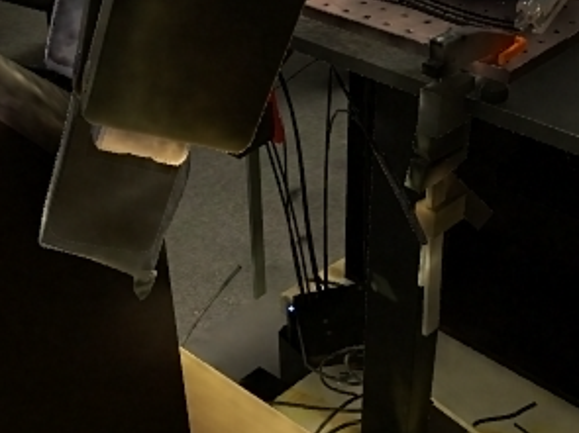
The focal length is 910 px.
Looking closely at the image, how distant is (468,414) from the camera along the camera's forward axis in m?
1.30

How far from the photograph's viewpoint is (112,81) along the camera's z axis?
5.23 inches

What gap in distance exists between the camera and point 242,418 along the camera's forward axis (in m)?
0.27

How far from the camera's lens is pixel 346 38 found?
0.89 metres

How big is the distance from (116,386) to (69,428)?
0.02 metres

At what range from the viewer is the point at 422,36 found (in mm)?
856

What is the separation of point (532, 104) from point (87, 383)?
0.60m

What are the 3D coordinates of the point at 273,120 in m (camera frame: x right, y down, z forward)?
(-0.018, -0.104, 1.006)

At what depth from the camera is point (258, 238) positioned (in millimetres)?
1075

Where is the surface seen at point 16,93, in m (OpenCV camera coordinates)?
(-0.059, -0.027, 0.196)

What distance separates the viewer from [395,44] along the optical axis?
868mm

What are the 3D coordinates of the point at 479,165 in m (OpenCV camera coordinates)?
(0.320, -0.084, 1.606)

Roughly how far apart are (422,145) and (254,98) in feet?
2.21

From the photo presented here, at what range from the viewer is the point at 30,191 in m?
0.20

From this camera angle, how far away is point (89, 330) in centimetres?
22.5
